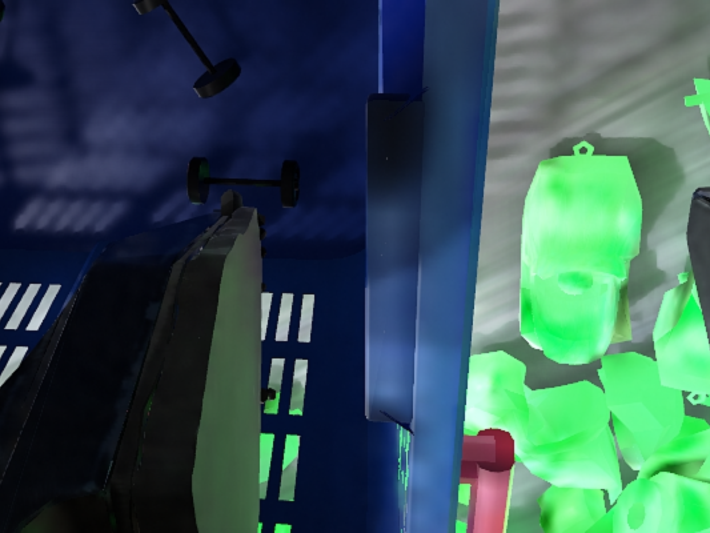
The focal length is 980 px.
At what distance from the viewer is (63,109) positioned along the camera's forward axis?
0.839 ft

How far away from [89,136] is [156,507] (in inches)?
8.56

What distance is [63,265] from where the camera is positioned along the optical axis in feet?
0.913

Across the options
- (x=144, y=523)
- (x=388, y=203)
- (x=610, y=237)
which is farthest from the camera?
(x=610, y=237)

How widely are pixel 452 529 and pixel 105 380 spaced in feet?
0.223

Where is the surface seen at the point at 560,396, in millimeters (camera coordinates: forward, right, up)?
(293, 61, -39)

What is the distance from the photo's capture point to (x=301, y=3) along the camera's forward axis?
233 millimetres

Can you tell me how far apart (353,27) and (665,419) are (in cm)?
13.4

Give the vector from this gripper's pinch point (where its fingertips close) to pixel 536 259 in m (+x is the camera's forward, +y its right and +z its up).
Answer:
(0.149, 0.035, -0.004)

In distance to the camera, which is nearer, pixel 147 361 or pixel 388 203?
pixel 147 361

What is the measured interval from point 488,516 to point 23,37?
18.2 cm

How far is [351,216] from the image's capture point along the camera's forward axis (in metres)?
0.267

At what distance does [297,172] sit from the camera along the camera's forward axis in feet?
0.841

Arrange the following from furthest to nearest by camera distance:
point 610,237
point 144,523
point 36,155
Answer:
point 36,155, point 610,237, point 144,523

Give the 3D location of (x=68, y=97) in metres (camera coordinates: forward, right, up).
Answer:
(0.254, -0.075, 0.044)

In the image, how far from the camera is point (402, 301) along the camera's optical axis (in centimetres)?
10.0

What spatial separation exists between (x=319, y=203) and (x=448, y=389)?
16.4 cm

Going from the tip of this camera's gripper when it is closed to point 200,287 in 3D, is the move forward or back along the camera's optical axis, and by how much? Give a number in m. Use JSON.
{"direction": "back", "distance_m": 0.033}

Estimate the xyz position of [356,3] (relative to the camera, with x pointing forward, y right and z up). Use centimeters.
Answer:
(23.1, 0.0, 6.2)

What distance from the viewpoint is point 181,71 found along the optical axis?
0.807ft

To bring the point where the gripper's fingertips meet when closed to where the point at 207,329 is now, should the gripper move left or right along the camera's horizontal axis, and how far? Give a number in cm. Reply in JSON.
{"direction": "left", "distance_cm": 2.2}

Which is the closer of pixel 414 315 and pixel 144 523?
pixel 144 523

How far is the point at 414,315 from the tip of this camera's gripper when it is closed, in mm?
13

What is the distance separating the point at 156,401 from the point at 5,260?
23.6 cm

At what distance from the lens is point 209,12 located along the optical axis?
0.775ft

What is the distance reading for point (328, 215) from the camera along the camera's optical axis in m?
0.267

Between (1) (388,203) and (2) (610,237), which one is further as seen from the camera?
(2) (610,237)
